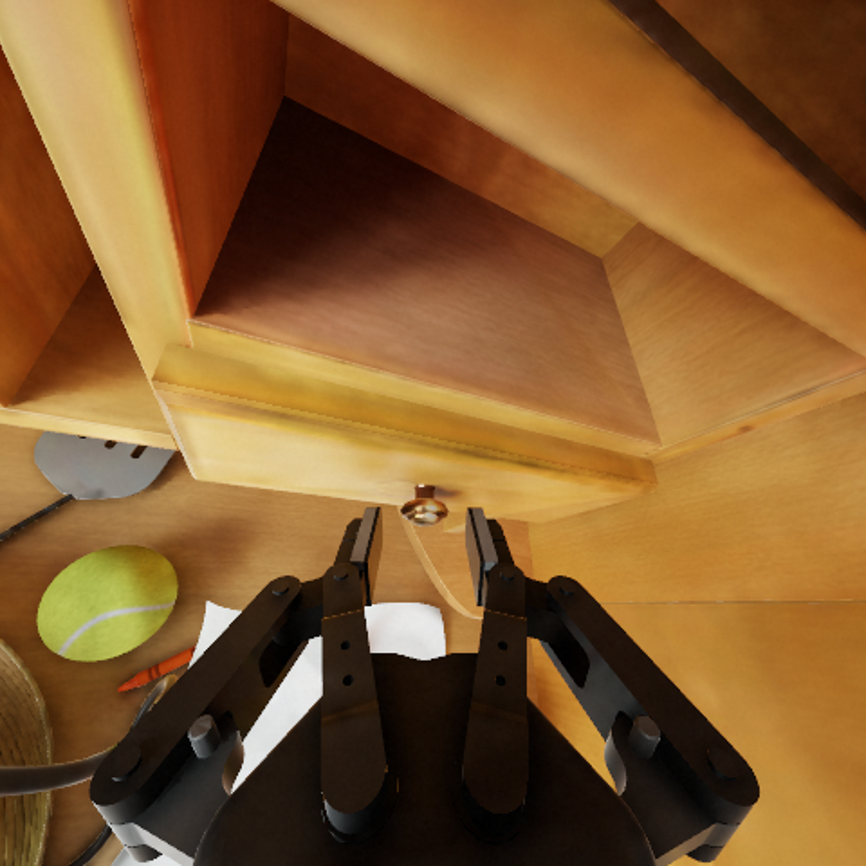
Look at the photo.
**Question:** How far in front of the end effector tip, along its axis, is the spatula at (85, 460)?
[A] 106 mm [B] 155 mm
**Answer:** A

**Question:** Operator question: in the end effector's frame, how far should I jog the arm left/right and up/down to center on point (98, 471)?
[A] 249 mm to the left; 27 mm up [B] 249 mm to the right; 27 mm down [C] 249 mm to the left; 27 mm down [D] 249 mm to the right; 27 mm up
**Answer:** C

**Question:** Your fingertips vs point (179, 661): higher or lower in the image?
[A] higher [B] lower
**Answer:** A

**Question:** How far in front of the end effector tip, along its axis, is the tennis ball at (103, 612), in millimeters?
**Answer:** 11 mm

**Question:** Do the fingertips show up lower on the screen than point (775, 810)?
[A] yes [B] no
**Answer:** B

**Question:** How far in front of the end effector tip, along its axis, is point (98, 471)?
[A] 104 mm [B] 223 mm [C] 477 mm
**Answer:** A

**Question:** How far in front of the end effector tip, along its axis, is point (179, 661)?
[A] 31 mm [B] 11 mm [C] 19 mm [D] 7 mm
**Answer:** A

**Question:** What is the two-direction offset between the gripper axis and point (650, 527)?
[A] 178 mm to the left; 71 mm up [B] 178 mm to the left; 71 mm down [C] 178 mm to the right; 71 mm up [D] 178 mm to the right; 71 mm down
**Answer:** D

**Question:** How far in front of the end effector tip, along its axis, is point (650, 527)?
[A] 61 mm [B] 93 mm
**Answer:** B

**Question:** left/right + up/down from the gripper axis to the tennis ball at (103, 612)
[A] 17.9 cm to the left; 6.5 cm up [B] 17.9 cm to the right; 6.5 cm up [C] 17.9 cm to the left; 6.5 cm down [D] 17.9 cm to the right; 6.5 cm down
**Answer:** C

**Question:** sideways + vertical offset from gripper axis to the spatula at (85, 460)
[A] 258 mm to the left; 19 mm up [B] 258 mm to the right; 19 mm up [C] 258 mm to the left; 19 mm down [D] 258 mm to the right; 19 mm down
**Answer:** C

